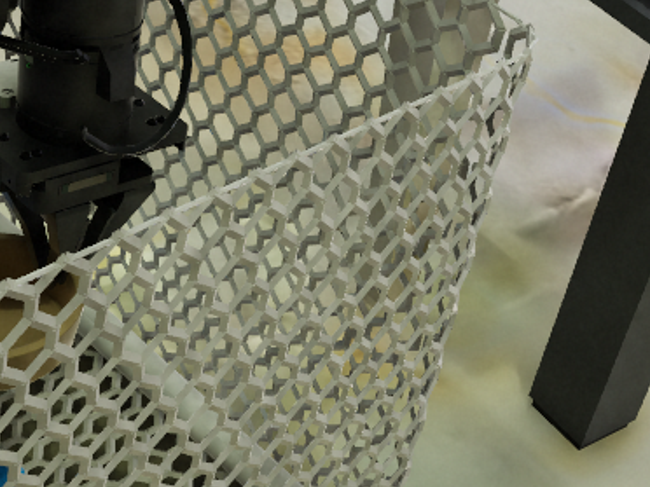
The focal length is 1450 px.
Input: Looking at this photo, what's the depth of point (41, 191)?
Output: Approximately 70.2 cm
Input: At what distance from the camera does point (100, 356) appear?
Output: Approximately 95.6 cm
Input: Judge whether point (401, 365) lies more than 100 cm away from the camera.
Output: No
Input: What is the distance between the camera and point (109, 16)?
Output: Approximately 67.9 cm
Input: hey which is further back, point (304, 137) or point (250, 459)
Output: Point (304, 137)
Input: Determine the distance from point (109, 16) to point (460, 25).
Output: Approximately 16.2 cm
